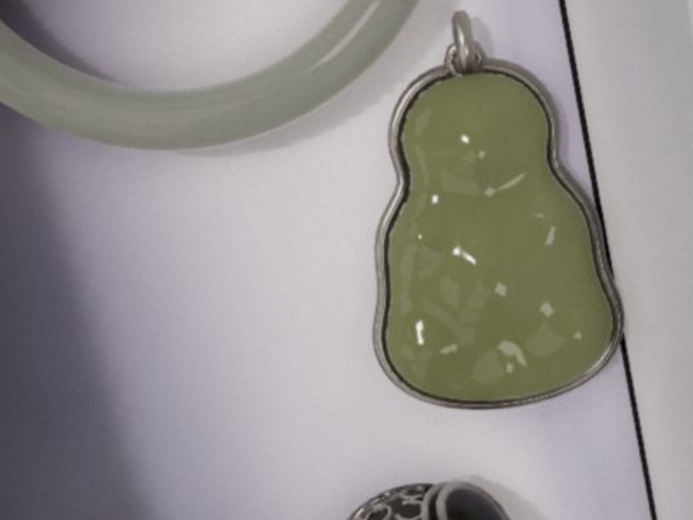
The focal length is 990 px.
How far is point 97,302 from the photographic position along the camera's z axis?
0.130 m

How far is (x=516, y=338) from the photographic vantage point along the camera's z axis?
0.122 meters

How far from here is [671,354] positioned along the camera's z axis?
0.363ft

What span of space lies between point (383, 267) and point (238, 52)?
3.2 cm

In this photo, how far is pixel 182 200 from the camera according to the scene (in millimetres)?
127

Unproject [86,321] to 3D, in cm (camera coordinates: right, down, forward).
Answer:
(-3.4, 0.8, 13.1)

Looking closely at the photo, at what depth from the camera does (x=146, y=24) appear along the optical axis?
0.123 metres

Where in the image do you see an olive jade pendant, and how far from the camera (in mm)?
(489, 203), 119 mm

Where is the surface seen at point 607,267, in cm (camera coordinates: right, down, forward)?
(3.3, 0.1, 12.5)

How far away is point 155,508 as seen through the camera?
0.446ft

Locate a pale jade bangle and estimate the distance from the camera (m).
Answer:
(381, 17), 0.112 m

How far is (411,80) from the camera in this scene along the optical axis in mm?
123

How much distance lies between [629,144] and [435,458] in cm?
5.1

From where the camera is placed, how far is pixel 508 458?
0.438ft

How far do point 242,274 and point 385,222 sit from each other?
0.066 feet
